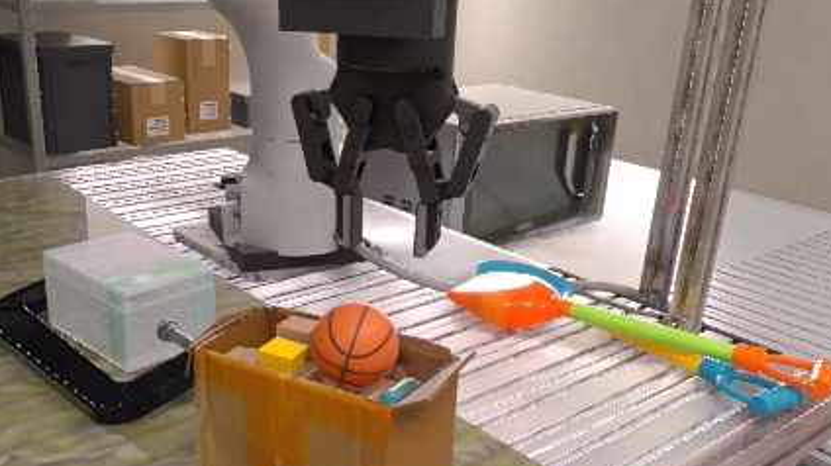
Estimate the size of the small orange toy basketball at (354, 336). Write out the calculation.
Actual span ≈ 6.0 cm
Edges: (354, 302), (354, 389)
Apparent span = 389 - 302 = 87 px
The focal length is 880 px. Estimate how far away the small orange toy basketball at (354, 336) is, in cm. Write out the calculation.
Distance = focal length × actual span / apparent span = 880 × 6.0 / 87 = 60.7 cm
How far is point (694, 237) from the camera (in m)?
0.952
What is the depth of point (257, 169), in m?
1.090
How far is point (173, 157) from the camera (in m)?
1.697
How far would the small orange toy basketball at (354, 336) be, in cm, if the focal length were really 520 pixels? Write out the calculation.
Distance = focal length × actual span / apparent span = 520 × 6.0 / 87 = 35.9 cm
